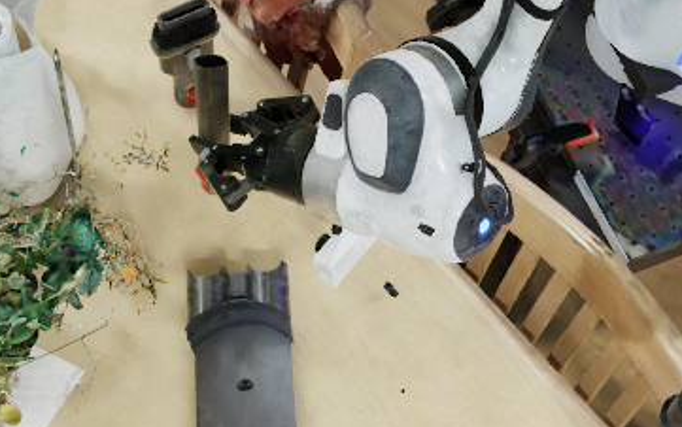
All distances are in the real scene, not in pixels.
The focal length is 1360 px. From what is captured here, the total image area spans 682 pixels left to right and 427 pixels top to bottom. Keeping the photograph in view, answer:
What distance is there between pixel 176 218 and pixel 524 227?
0.37 metres

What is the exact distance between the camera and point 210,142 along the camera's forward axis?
1.31 metres

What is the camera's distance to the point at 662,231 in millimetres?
1437

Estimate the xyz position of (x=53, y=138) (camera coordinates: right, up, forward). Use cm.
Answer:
(-28.7, 7.5, 138.7)

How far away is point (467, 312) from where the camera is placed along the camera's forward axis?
1435 mm

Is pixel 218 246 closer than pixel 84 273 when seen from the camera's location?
No

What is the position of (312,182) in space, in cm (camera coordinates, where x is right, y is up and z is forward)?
(-2.4, 2.7, 118.7)

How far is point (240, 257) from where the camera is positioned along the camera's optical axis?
144.9 centimetres

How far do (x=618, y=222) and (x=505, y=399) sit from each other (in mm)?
226

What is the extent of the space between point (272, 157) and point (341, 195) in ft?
0.32

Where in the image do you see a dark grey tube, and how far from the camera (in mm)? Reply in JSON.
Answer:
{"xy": [212, 119], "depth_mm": 1291}

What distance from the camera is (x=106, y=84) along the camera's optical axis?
5.041ft

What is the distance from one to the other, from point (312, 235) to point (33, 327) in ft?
1.24

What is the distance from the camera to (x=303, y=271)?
1446 millimetres

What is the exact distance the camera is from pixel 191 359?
4.576 feet

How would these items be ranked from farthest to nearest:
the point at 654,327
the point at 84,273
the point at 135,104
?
the point at 135,104 → the point at 654,327 → the point at 84,273

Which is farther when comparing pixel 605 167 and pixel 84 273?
pixel 605 167

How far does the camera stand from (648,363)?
1345 millimetres
